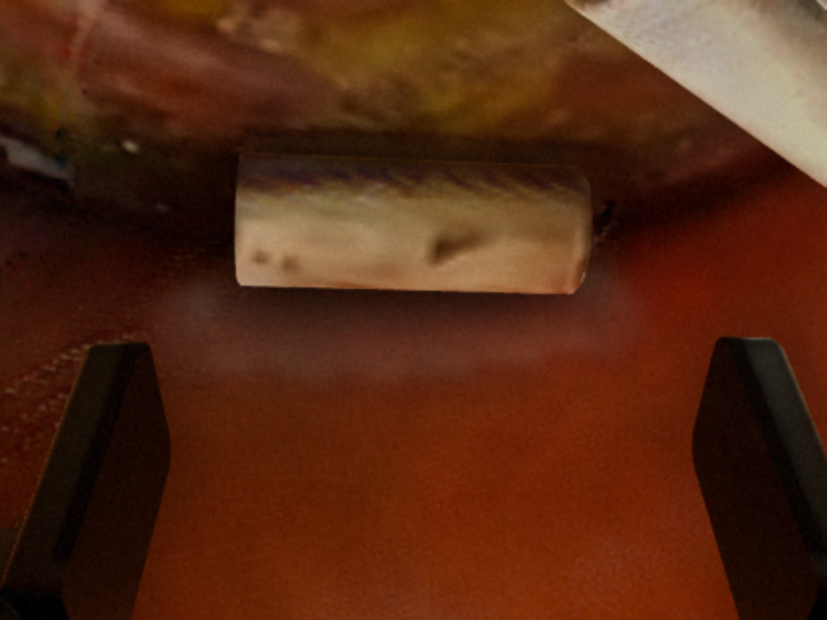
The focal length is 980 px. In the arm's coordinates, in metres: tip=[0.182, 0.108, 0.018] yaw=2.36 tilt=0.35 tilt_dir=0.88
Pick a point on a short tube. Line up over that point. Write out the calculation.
Short tube: pixel (462, 231)
Where the gripper would land: (418, 103)
Offset right in the image ≈ 0.007 m
Offset up in the image ≈ -0.011 m
Image right, in the arm's axes = (cos(yaw), sin(yaw)) = (cos(2.36), sin(2.36)) = (-0.710, 0.704)
Image up, in the arm's axes = (-sin(yaw), cos(yaw)) = (-0.704, -0.710)
Move = offset right · image right + offset up · image up = 0.007 · (-0.710, 0.704) + (-0.011) · (-0.704, -0.710) = (0.003, 0.013) m
New position = tip + move = (0.182, 0.108) + (0.003, 0.013) = (0.185, 0.121) m
Distance to move = √(0.003² + 0.013²) = 0.013 m
Lined up to begin with (within 0.02 m)? 0.013 < 0.02, so yes
